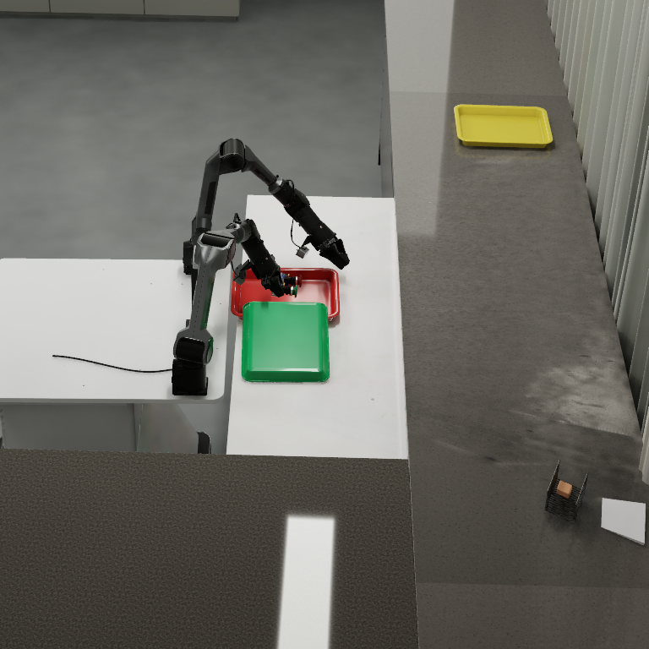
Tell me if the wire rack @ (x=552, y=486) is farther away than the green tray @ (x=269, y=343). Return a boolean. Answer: False
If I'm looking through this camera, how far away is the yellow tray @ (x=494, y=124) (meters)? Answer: The depth is 5.42 m.
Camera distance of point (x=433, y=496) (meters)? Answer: Around 3.90 m.
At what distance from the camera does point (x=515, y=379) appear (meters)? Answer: 4.28 m, roughly.
